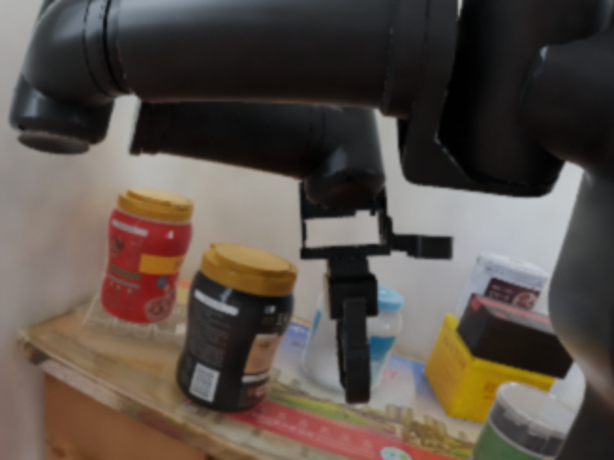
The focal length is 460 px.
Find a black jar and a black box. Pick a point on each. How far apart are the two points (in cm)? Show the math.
Black jar: at (226, 322), depth ≈ 52.5 cm
Black box: at (483, 346), depth ≈ 69.8 cm
Difference across the image ≈ 37.3 cm
Depth difference = 69.8 − 52.5 = 17.3 cm
Total distance = √(difference across the image² + depth difference²) = √(37.3² + 17.3²) = 41.1 cm
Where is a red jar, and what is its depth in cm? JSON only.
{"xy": [154, 276], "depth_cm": 65.5}
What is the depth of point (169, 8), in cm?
18.4
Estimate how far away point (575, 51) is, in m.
0.170
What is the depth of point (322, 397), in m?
0.696
